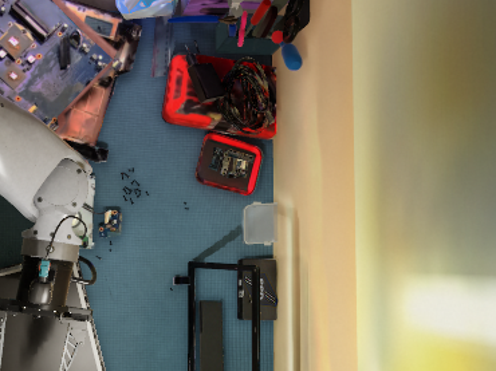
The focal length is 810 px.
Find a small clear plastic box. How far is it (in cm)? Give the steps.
Position in the image: (255, 229)
Edge pixels: (259, 202), (259, 243)
Apparent size = 243 − 202 = 41 px
Physical size ≈ 6.5 cm
Distance = focal length × physical size ÷ apparent size = 810 × 6.5 ÷ 41 = 128.4 cm
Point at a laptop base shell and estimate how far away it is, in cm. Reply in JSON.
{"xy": [89, 107], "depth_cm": 126.9}
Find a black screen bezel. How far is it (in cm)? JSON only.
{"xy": [255, 306], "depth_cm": 108.1}
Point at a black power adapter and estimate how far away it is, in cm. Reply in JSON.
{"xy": [208, 78], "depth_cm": 125.9}
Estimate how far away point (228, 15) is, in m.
1.232
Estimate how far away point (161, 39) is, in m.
1.306
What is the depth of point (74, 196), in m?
1.057
